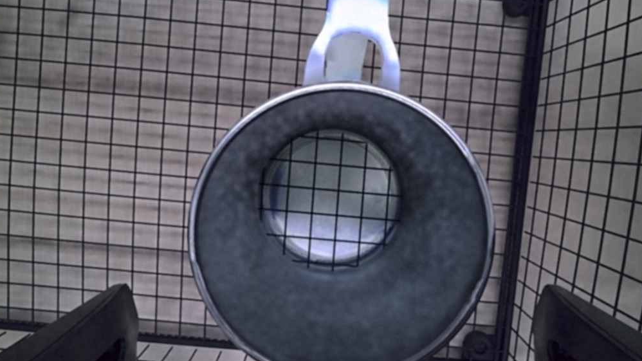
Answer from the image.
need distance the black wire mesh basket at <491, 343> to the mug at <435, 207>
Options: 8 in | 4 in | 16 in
4 in

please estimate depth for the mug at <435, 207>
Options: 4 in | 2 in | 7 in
7 in

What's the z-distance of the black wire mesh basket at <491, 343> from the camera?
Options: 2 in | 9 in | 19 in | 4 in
9 in

